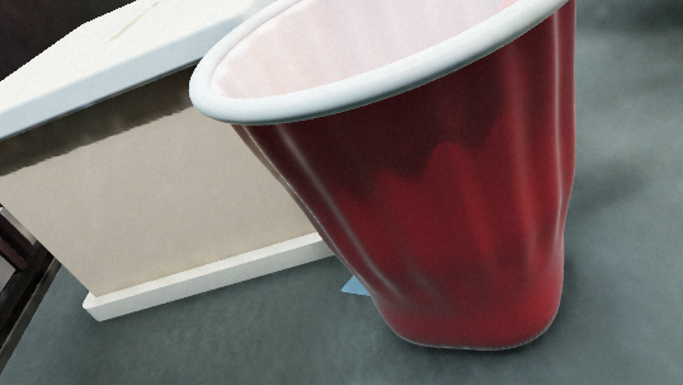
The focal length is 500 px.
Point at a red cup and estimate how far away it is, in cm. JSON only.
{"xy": [384, 90], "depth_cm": 8.6}
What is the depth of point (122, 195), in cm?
21.5
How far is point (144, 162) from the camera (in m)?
0.206
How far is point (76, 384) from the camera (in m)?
0.224
